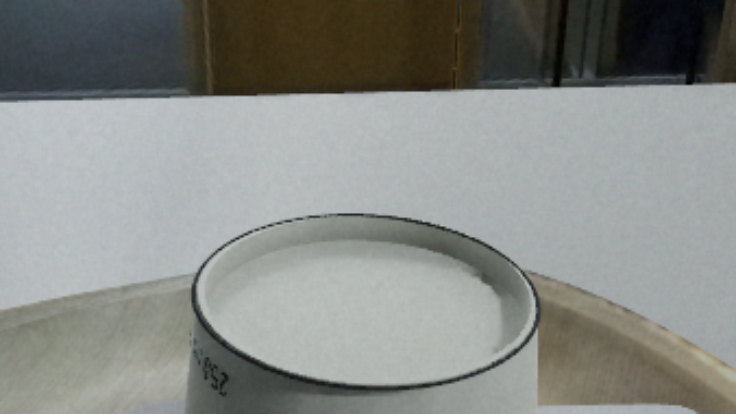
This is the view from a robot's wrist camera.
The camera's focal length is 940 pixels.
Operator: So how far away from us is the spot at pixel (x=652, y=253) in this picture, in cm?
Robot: About 44.0 cm from the camera.
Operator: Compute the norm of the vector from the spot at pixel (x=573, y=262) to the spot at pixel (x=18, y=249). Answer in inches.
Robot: Straight line: 10.1 in.
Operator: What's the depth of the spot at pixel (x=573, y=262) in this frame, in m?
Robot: It's roughly 0.429 m from the lens.
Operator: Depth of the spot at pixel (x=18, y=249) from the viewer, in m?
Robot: Estimated at 0.427 m.
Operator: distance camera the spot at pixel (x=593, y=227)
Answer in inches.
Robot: 18.4 in, roughly.
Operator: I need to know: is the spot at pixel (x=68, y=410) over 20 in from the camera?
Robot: no
